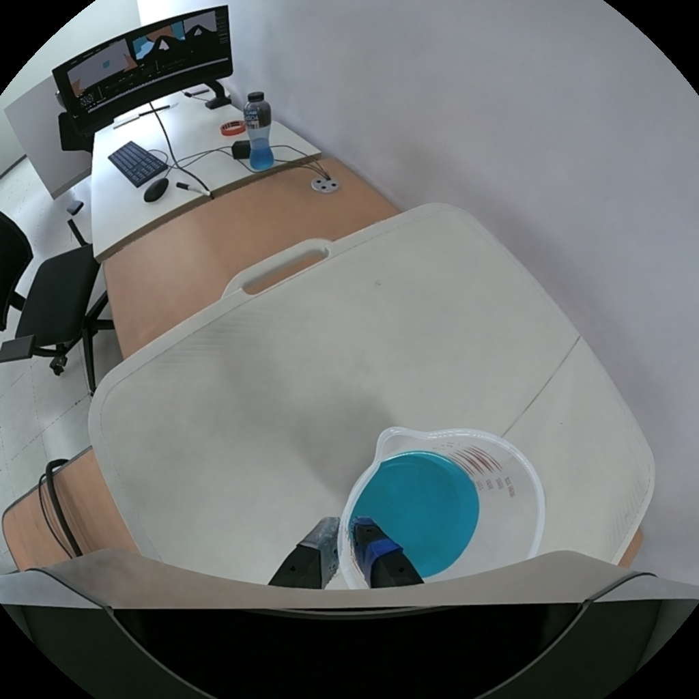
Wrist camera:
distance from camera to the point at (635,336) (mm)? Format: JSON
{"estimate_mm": 340}
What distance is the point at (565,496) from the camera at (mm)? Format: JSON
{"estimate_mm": 228}
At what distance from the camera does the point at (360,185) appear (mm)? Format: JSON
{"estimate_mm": 700}
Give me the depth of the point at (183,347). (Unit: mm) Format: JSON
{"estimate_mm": 253}
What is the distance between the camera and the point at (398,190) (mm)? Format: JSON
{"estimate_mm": 669}
